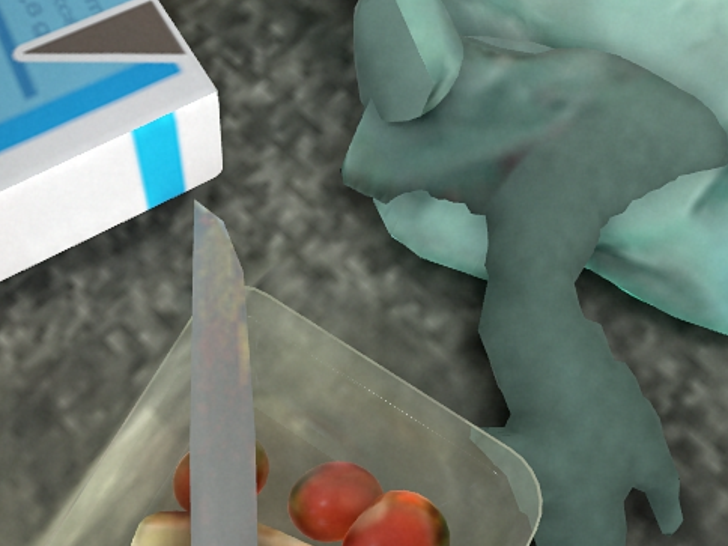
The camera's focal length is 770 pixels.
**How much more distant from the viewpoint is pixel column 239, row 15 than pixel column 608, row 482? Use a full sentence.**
The extra depth of pixel column 239, row 15 over pixel column 608, row 482 is 67mm.

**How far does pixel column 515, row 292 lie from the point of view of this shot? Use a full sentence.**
Relative to the camera, pixel column 515, row 292 sits at a depth of 198mm.

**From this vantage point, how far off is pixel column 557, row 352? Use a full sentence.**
The camera sees pixel column 557, row 352 at a depth of 190mm.

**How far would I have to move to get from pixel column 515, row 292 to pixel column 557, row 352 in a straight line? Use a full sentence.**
The distance separating pixel column 515, row 292 and pixel column 557, row 352 is roughly 19mm.

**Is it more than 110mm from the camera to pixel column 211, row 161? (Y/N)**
Y

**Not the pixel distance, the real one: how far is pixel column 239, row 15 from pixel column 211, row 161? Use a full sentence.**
The straight-line distance between pixel column 239, row 15 and pixel column 211, row 161 is 79mm.

